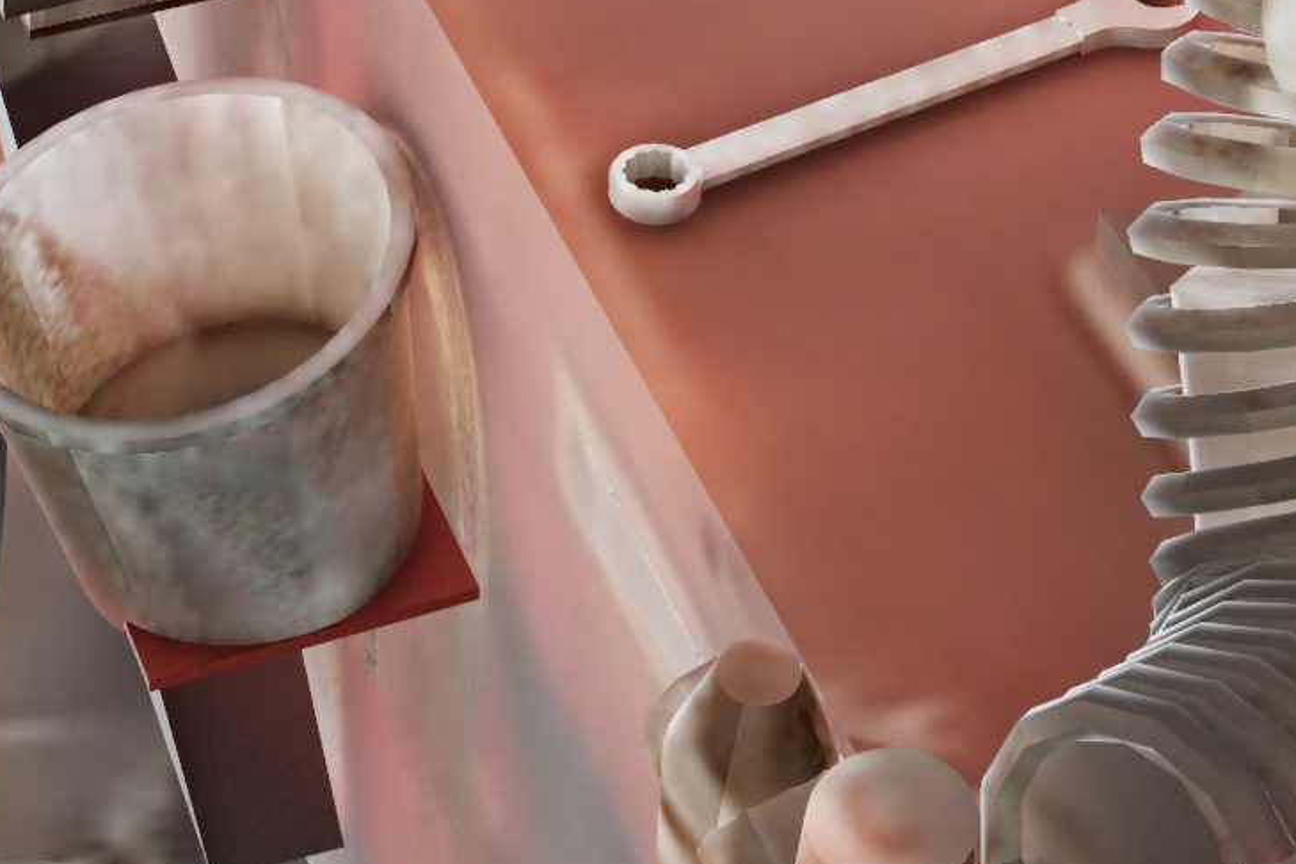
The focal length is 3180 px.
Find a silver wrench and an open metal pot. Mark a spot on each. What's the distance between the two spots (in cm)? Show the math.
Silver wrench: at (859, 112), depth ≈ 76.9 cm
Open metal pot: at (228, 239), depth ≈ 90.0 cm
Difference across the image ≈ 18.4 cm
Depth difference = 90.0 − 76.9 = 13.1 cm
Straight-line distance = √(difference across the image² + depth difference²) = √(18.4² + 13.1²) = 22.6 cm
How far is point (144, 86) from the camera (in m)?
0.922
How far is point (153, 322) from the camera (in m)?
0.913
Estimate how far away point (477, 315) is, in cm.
83.0
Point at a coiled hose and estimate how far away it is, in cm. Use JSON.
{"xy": [1247, 710], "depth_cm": 55.5}
